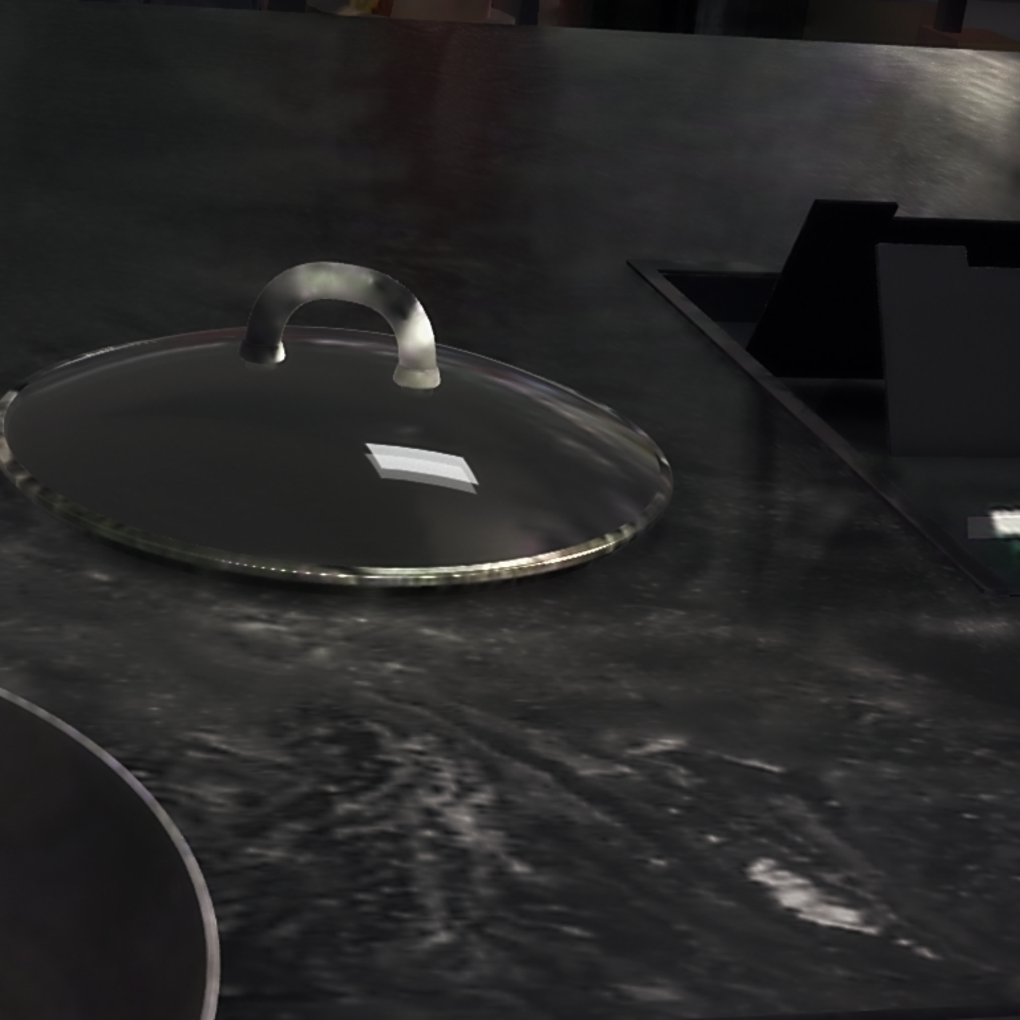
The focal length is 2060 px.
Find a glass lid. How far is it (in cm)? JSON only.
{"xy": [401, 494], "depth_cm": 64.9}
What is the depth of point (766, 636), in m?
0.629
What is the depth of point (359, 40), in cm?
155.3
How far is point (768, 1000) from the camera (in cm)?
45.3
